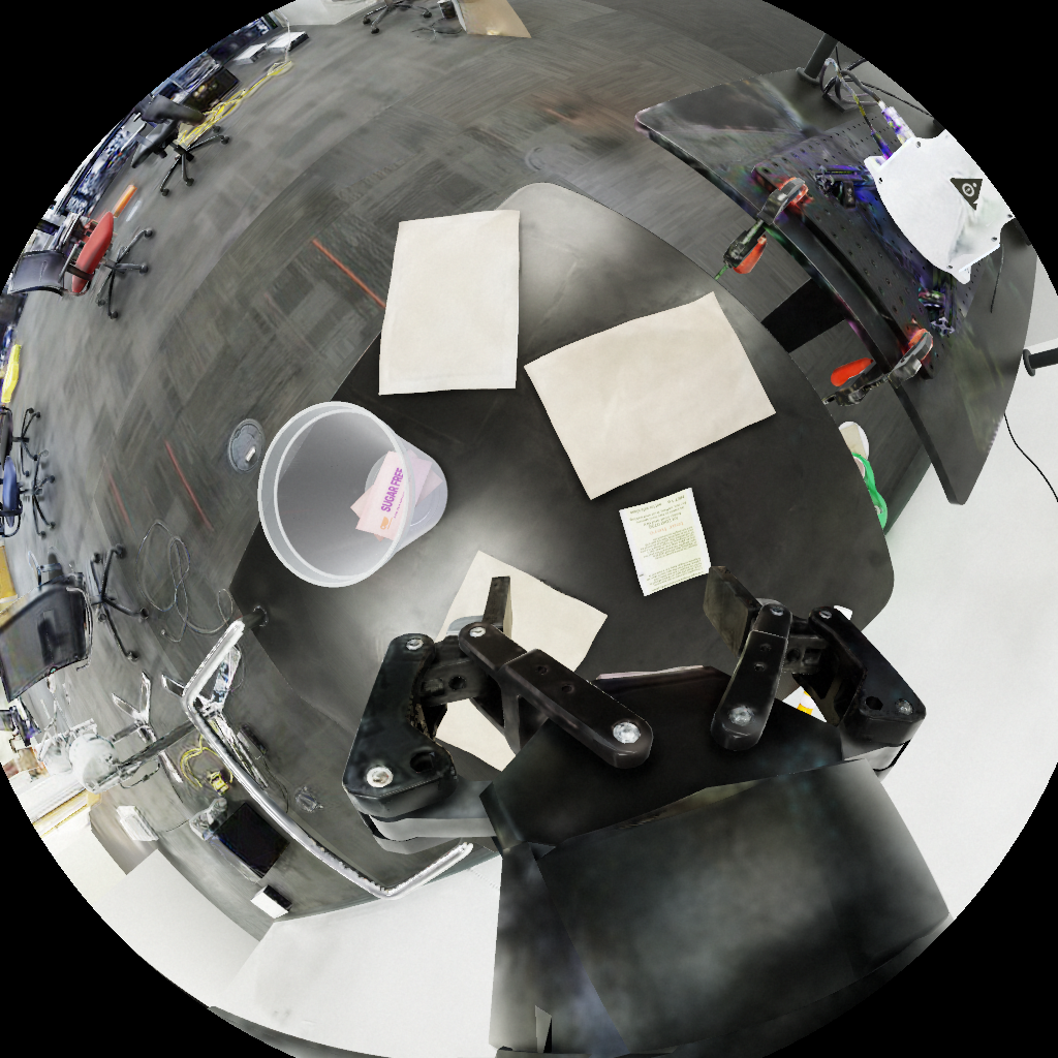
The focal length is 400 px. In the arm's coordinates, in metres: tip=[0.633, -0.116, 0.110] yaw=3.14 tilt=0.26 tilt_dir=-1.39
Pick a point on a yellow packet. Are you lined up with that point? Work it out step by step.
Yellow packet: at (654, 551)
Going straight down, the gripper lands at: (587, 546)
Error right in the picture ≈ 0.048 m
Error up in the picture ≈ -0.004 m
Picture right, in the arm's axes = (cos(yaw), sin(yaw)) = (cos(3.14), sin(3.14)) = (-1.000, 0.002)
Picture up, in the arm's axes = (-sin(yaw), cos(yaw)) = (-0.002, -1.000)
Move = error right × picture right + error up × picture up = 0.048 × (-1.000, 0.002) + (-0.004) × (-0.002, -1.000) = (-0.048, 0.004) m
New position = tip + move = (0.633, -0.116) + (-0.048, 0.004) = (0.585, -0.112) m
Distance to move = √((-0.048)² + 0.004²) = 0.048 m
Lined up (within 0.02 m)? 0.048 ≥ 0.02, so no
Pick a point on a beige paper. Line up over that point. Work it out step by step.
Beige paper: at (663, 377)
Going straight down, the gripper lands at: (587, 546)
Error right in the picture ≈ 0.061 m
Error up in the picture ≈ 0.121 m
Picture right, in the arm's axes = (cos(yaw), sin(yaw)) = (cos(3.14), sin(3.14)) = (-1.000, 0.002)
Picture up, in the arm's axes = (-sin(yaw), cos(yaw)) = (-0.002, -1.000)
Move = error right × picture right + error up × picture up = 0.061 × (-1.000, 0.002) + 0.121 × (-0.002, -1.000) = (-0.061, -0.121) m
New position = tip + move = (0.633, -0.116) + (-0.061, -0.121) = (0.572, -0.237) m
Distance to move = √((-0.061)² + (-0.121)²) = 0.136 m
Lined up before moving (within 0.02 m)? 0.136 ≥ 0.02, so no
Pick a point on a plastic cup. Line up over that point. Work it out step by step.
Plastic cup: at (304, 540)
Going straight down, the gripper lands at: (587, 546)
Error right in the picture ≈ -0.166 m
Error up in the picture ≈ 0.019 m
Picture right, in the arm's axes = (cos(yaw), sin(yaw)) = (cos(3.14), sin(3.14)) = (-1.000, 0.002)
Picture up, in the arm's axes = (-sin(yaw), cos(yaw)) = (-0.002, -1.000)
Move = error right × picture right + error up × picture up = -0.166 × (-1.000, 0.002) + 0.019 × (-0.002, -1.000) = (0.166, -0.019) m
New position = tip + move = (0.633, -0.116) + (0.166, -0.019) = (0.799, -0.135) m
Distance to move = √(0.166² + (-0.019)²) = 0.167 m
Lined up before moving (within 0.02 m)? 0.167 ≥ 0.02, so no
